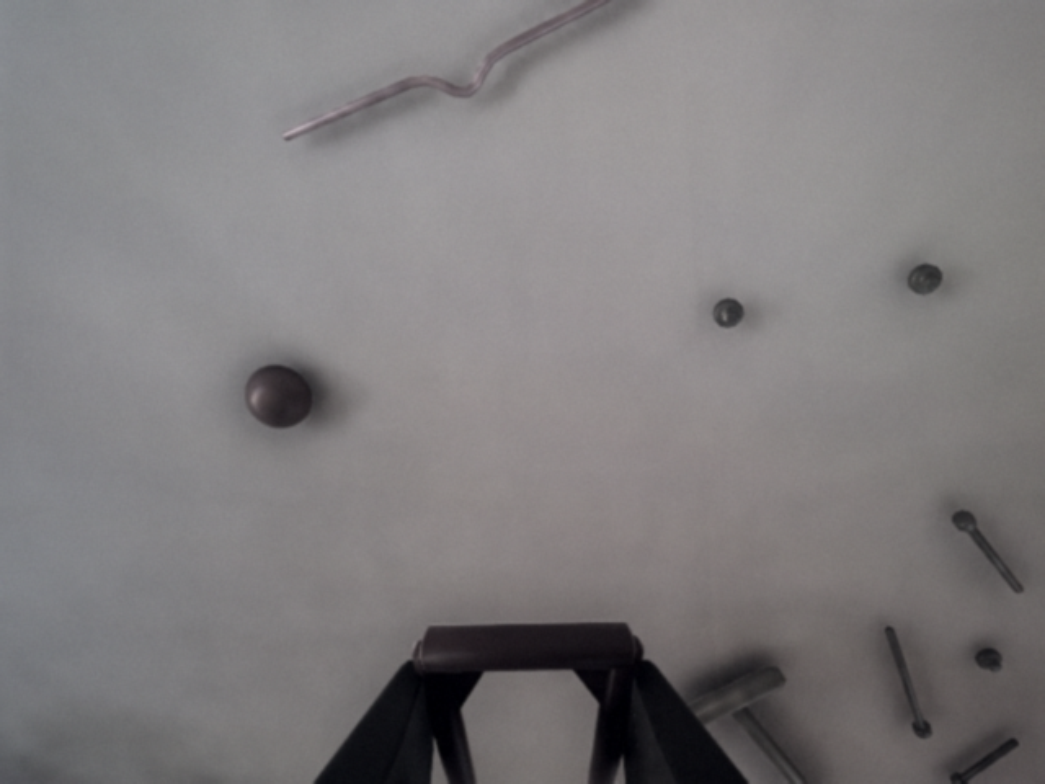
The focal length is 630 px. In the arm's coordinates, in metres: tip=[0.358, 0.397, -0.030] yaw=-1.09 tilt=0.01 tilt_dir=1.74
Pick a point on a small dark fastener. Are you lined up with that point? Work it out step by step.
Small dark fastener: at (969, 773)
Where the gripper would land: (529, 558)
Error right in the picture ≈ 0.087 m
Error up in the picture ≈ -0.049 m
Picture right, in the arm's axes = (cos(yaw), sin(yaw)) = (cos(-1.09), sin(-1.09)) = (0.462, -0.887)
Picture up, in the arm's axes = (-sin(yaw), cos(yaw)) = (0.887, 0.462)
Move = error right × picture right + error up × picture up = 0.087 × (0.462, -0.887) + (-0.049) × (0.887, 0.462) = (-0.003, -0.100) m
Target = tip + move = (0.358, 0.397) + (-0.003, -0.100) = (0.355, 0.297) m
Distance to move = √((-0.003)² + (-0.100)²) = 0.100 m
Lined up (within 0.02 m)? 0.100 ≥ 0.02, so no
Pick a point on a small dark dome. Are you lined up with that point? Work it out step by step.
Small dark dome: at (275, 391)
Where the gripper would land: (529, 558)
Error right in the picture ≈ -0.037 m
Error up in the picture ≈ 0.034 m
Picture right, in the arm's axes = (cos(yaw), sin(yaw)) = (cos(-1.09), sin(-1.09)) = (0.462, -0.887)
Picture up, in the arm's axes = (-sin(yaw), cos(yaw)) = (0.887, 0.462)
Move = error right × picture right + error up × picture up = -0.037 × (0.462, -0.887) + 0.034 × (0.887, 0.462) = (0.013, 0.049) m
Target = tip + move = (0.358, 0.397) + (0.013, 0.049) = (0.371, 0.446) m
Distance to move = √(0.013² + 0.049²) = 0.051 m
Lined up (within 0.02 m)? 0.051 ≥ 0.02, so no
